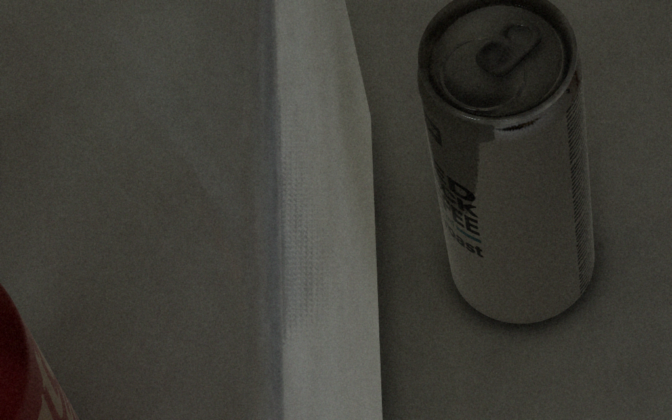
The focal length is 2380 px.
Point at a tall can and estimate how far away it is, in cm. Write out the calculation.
Pixel: (484, 62)
Edges: (432, 165), (587, 155)
Apparent size = sqrt((587 - 432)^2 + (165 - 155)^2) = 155 px
Physical size: about 5.6 cm
Distance = focal length * physical size / apparent size = 2380 * 5.6 / 155 = 86.0 cm
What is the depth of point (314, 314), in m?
0.682
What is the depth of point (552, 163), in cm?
82.8
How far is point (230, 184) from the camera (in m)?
0.616
